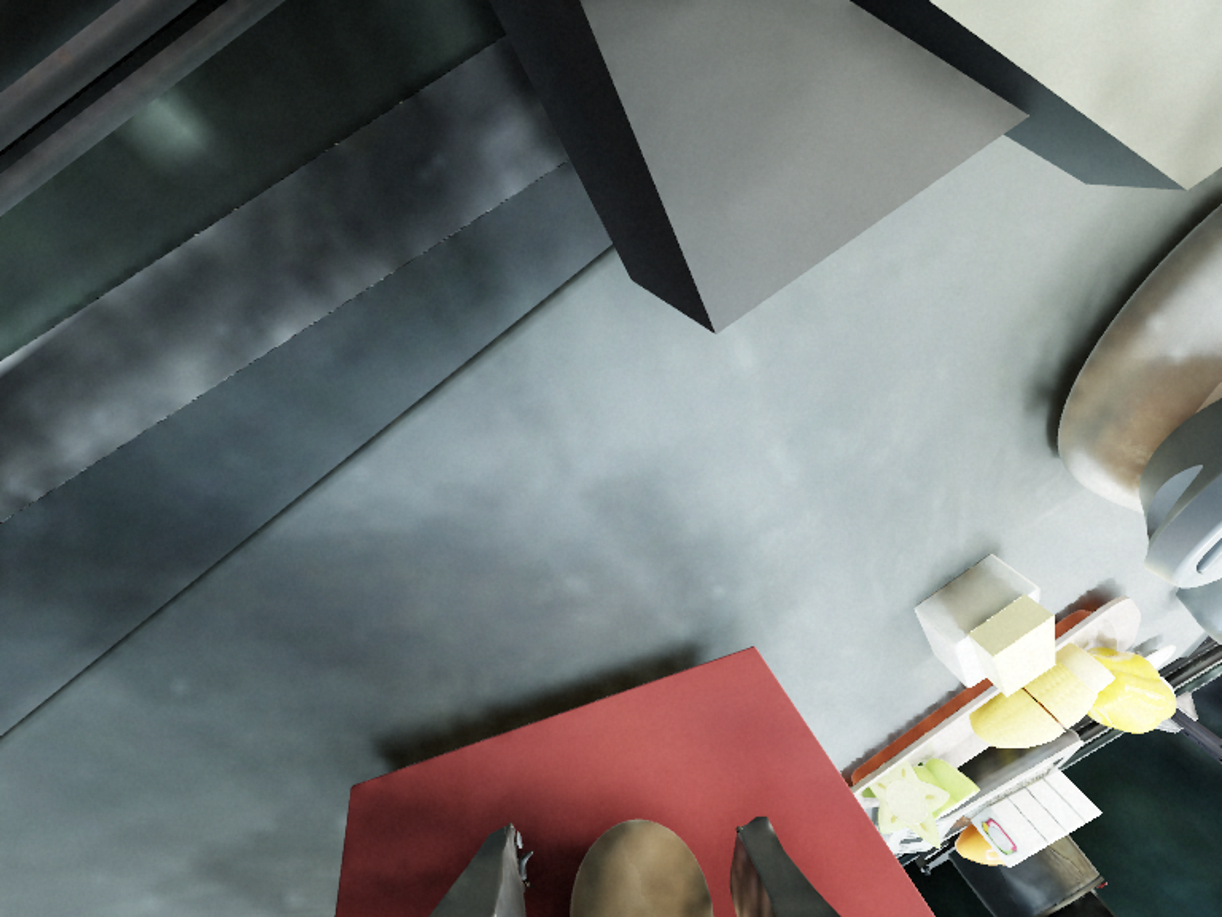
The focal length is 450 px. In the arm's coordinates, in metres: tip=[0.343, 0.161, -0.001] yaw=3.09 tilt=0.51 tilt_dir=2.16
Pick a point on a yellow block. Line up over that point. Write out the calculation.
Yellow block: pixel (1031, 628)
Where the gripper would land: (573, 641)
Offset right in the picture ≈ 0.157 m
Offset up in the picture ≈ -0.027 m, ignoring height (the point only appears above the landing spot because of the viewpoint)
Picture right, in the arm's axes = (cos(yaw), sin(yaw)) = (cos(3.09), sin(3.09)) = (-0.999, 0.052)
Picture up, in the arm's axes = (-sin(yaw), cos(yaw)) = (-0.052, -0.999)
Move = offset right × picture right + offset up × picture up = 0.157 × (-0.999, 0.052) + (-0.027) × (-0.052, -0.999) = (-0.155, 0.035) m
Target = tip + move = (0.343, 0.161) + (-0.155, 0.035) = (0.188, 0.196) m
Length of the move = √((-0.155)² + 0.035²) = 0.159 m
Lined up before moving (within 0.02 m)? 0.159 ≥ 0.02, so no
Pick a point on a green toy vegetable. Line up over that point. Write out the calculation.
Green toy vegetable: pixel (918, 796)
Where the gripper would land: (573, 641)
Offset right in the picture ≈ 0.216 m
Offset up in the picture ≈ -0.242 m
Picture right, in the arm's axes = (cos(yaw), sin(yaw)) = (cos(3.09), sin(3.09)) = (-0.999, 0.052)
Picture up, in the arm's axes = (-sin(yaw), cos(yaw)) = (-0.052, -0.999)
Move = offset right × picture right + offset up × picture up = 0.216 × (-0.999, 0.052) + (-0.242) × (-0.052, -0.999) = (-0.203, 0.253) m
Target = tip + move = (0.343, 0.161) + (-0.203, 0.253) = (0.140, 0.414) m
Length of the move = √((-0.203)² + 0.253²) = 0.324 m
Lined up before moving (within 0.02 m)? 0.324 ≥ 0.02, so no
